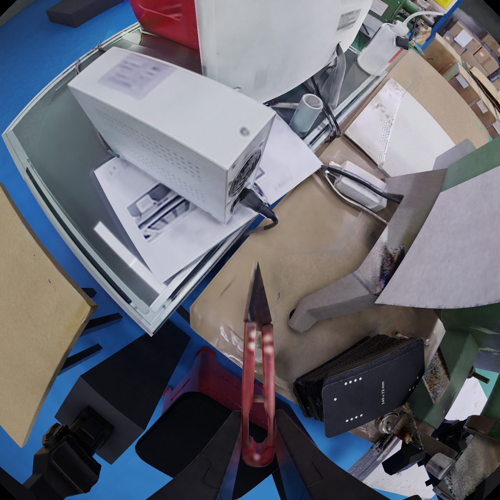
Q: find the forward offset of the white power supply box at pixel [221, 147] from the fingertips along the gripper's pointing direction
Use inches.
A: ~3.8 inches.
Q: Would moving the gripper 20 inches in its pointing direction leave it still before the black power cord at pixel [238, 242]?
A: No.
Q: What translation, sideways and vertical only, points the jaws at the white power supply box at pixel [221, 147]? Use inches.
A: Left 1.0 inches, then up 5.5 inches.
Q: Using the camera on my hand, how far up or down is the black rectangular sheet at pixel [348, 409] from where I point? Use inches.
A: Down 4.3 inches.
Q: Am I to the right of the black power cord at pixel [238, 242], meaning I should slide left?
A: Yes.
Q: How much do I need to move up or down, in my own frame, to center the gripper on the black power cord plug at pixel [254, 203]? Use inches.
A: Up 3.8 inches.
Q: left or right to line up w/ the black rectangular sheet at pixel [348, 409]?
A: Right.
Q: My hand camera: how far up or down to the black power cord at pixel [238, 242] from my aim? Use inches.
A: Up 1.5 inches.
